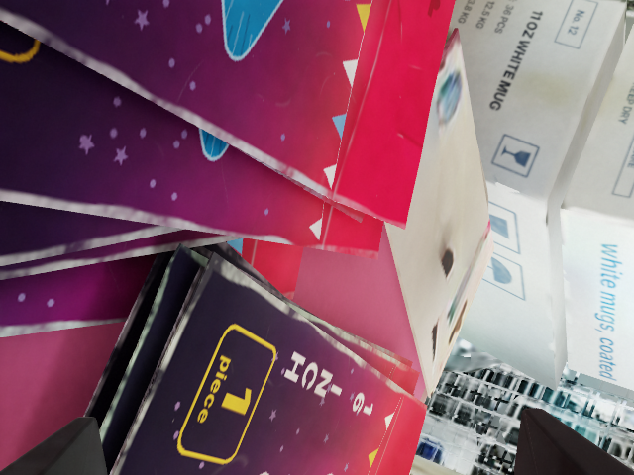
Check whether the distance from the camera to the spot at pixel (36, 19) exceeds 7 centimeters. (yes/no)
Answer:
yes
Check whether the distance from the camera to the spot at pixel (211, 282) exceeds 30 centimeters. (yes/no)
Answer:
no
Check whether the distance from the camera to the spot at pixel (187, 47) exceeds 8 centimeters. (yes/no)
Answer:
yes
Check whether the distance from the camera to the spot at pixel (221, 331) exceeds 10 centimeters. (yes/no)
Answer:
yes
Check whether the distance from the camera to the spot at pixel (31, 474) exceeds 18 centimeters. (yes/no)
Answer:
no
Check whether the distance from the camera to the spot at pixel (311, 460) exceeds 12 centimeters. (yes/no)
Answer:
yes
